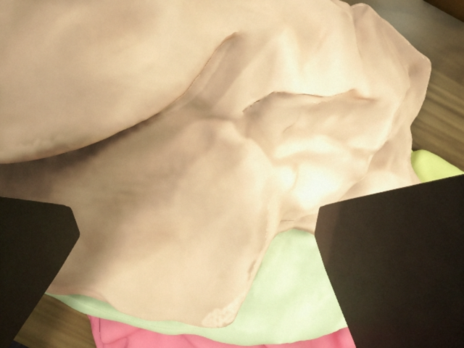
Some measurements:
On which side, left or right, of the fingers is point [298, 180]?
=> Right!
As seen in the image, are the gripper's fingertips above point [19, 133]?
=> No.
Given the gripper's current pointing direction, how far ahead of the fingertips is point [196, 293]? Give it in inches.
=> I'd say 0.9 in.
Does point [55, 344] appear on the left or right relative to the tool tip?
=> I'd say left.
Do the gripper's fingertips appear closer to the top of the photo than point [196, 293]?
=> Yes.
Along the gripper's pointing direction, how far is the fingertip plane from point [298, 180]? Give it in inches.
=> 2.8 in forward.
